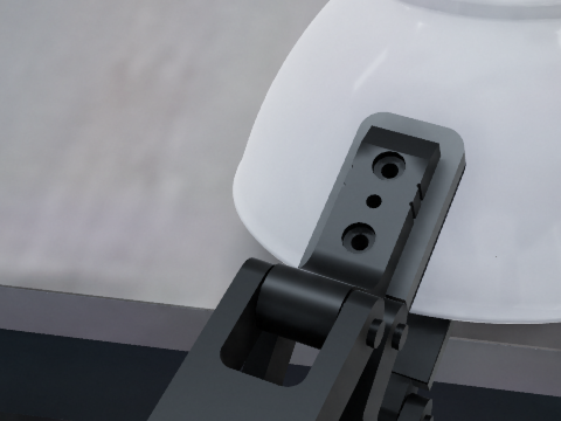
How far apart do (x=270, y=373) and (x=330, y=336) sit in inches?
1.21

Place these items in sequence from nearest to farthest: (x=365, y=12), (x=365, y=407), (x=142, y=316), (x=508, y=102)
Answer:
(x=365, y=407) → (x=508, y=102) → (x=365, y=12) → (x=142, y=316)

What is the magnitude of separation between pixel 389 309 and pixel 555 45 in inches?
3.34

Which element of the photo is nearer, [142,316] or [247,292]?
[247,292]

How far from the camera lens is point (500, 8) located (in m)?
0.264

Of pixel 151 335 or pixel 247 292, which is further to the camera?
pixel 151 335

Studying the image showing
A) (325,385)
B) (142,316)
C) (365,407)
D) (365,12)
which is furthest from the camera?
(142,316)

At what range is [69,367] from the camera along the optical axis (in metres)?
0.585

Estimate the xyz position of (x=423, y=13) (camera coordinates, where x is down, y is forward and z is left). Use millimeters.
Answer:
(-45, 271, -32)

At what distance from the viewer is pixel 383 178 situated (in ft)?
0.753

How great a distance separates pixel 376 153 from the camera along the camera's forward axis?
23.0 centimetres

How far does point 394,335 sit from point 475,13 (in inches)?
3.39

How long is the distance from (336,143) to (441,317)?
1.83 inches

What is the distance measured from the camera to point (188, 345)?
0.350 meters

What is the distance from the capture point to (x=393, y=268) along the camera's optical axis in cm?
22.4

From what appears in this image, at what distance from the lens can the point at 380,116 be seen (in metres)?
0.242

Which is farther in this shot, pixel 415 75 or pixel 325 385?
pixel 415 75

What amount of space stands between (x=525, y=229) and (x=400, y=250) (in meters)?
0.048

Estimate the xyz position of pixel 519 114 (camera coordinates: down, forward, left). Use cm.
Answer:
(-2.1, 26.2, -5.2)

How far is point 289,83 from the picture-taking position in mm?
297

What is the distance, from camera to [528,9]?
264 mm

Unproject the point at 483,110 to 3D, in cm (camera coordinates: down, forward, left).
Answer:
(-2.2, 26.2, -4.4)

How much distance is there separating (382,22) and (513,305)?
0.234 ft
